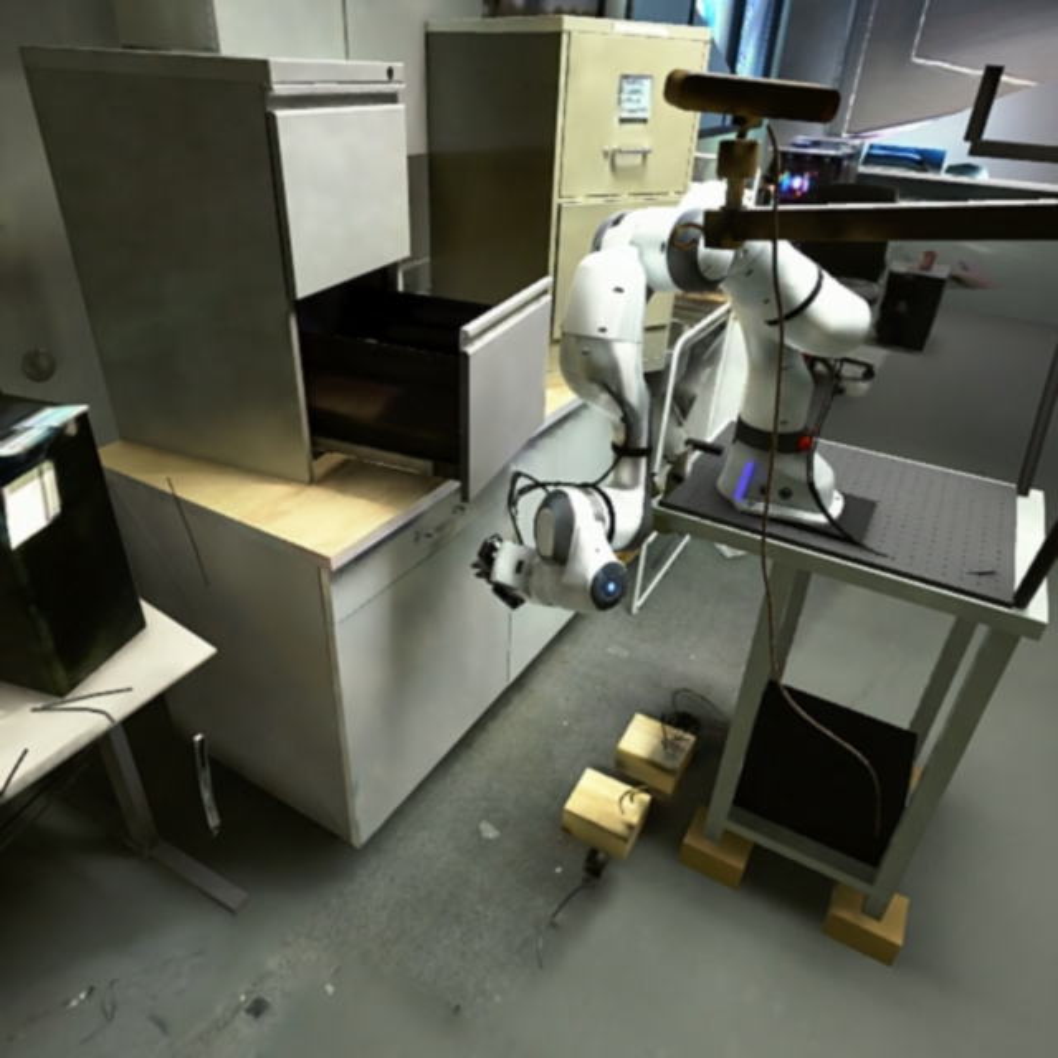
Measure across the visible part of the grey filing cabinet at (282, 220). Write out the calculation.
Actual size ≈ 68.1 cm
Opposite edges: (269, 475), (291, 58)
Size in the image = √((291 − 269)² + (475 − 58)²) = 418 px
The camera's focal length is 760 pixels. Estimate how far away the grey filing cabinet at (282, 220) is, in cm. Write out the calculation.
Distance from the camera = focal length × actual size / size in the image = 760 × 68.1 / 418 = 123.8 cm
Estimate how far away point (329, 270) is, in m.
1.292
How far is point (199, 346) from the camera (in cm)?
135.0
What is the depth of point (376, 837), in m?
1.798
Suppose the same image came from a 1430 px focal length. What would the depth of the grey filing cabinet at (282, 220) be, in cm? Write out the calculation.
Distance from the camera = focal length × actual size / size in the image = 1430 × 68.1 / 418 = 233.0 cm
